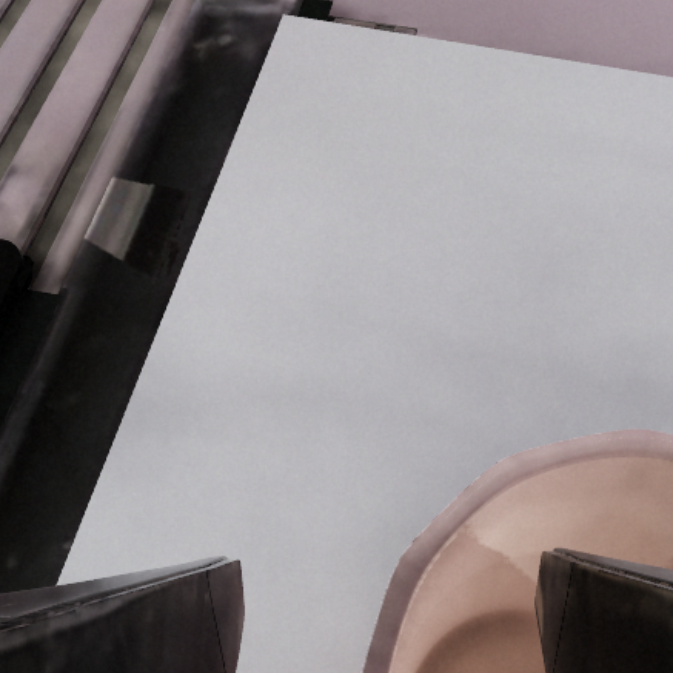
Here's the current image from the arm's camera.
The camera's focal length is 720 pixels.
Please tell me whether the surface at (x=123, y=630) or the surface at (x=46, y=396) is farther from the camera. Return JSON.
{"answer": "surface at (x=46, y=396)"}
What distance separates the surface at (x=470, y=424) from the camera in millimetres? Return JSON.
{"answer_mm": 227}
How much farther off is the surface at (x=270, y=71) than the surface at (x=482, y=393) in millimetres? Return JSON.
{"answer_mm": 75}
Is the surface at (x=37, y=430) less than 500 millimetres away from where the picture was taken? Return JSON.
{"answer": true}
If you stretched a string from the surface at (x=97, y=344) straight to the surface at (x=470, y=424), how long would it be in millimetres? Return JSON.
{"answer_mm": 130}
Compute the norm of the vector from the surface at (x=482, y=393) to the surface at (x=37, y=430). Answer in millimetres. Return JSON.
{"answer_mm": 143}
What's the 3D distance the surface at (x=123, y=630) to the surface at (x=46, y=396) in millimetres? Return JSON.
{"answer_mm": 191}
